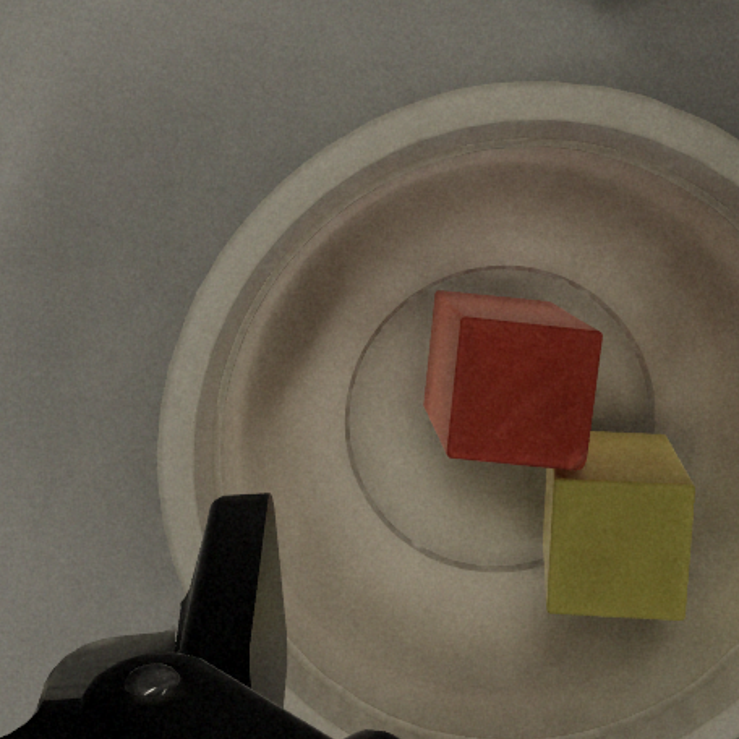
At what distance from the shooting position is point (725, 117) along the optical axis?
13.49 inches

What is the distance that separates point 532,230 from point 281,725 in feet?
0.795

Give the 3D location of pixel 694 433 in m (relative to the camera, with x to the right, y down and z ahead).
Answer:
(0.080, 0.016, 0.343)

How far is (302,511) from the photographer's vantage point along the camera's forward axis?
0.339m

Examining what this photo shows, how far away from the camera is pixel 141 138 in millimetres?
338

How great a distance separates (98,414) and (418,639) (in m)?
0.097

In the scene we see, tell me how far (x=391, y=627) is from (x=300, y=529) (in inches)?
1.32

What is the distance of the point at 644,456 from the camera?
0.312 m

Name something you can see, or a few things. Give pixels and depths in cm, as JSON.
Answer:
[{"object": "red block", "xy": [488, 349], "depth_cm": 28.0}, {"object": "yellow block", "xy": [644, 535], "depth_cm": 28.5}]

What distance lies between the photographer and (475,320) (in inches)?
11.01

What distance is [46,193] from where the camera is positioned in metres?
0.339

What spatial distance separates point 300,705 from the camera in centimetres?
29.6

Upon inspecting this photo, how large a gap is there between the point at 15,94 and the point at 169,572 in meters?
0.121

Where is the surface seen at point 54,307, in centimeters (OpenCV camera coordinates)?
(-7.6, -1.5, 34.3)

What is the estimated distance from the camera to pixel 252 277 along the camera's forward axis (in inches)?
11.20
